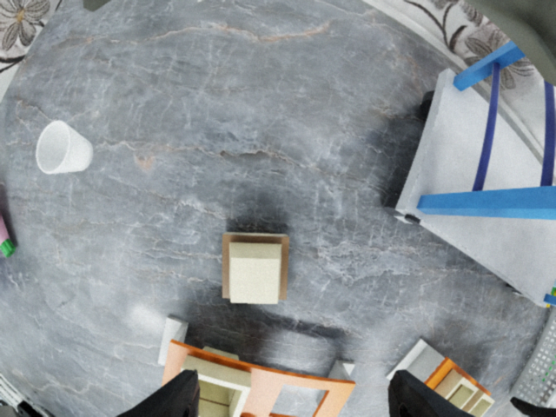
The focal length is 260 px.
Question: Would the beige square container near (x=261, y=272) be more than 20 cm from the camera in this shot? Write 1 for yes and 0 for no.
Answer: 0

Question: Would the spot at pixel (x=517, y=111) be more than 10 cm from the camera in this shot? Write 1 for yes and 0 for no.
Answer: 1

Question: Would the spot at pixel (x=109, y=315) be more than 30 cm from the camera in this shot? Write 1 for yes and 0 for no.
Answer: 0

